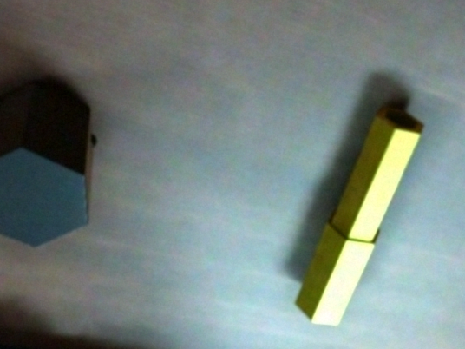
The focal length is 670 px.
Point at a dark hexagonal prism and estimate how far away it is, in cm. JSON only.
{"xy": [28, 159], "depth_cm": 17.4}
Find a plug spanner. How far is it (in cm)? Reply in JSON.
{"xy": [326, 279], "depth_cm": 25.1}
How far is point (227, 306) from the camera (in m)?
0.28
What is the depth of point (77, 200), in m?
0.18
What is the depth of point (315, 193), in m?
0.25
